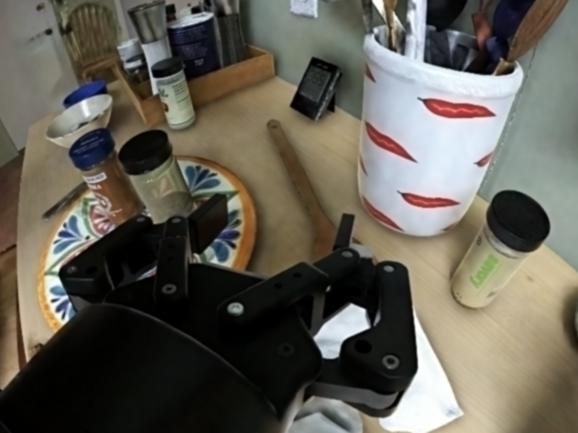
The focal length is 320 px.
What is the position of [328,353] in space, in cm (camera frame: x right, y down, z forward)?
(3.0, 10.8, 23.4)

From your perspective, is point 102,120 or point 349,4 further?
point 102,120

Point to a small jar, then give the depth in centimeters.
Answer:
(489, 260), 20.0 centimeters

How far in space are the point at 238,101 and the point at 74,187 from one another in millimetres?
311

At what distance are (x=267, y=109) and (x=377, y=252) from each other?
315 mm

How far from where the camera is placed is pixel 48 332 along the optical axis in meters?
0.256

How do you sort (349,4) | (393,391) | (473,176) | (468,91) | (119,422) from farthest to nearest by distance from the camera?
(349,4)
(473,176)
(468,91)
(393,391)
(119,422)

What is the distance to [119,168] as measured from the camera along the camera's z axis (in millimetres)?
298

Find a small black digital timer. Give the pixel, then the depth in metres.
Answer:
(324, 75), 0.429 metres

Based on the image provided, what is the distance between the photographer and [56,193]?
40.7 cm

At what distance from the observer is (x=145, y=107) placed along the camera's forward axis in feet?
1.539

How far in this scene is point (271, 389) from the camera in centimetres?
7.7

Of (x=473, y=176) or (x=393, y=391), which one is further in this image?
(x=473, y=176)

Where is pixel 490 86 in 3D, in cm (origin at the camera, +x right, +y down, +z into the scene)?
(13.6, -8.8, 17.3)

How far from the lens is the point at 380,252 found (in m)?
0.301

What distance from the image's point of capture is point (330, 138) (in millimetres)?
432

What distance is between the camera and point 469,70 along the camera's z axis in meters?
0.239

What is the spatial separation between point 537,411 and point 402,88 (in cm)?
28.8

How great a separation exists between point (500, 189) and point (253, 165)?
30.9 cm
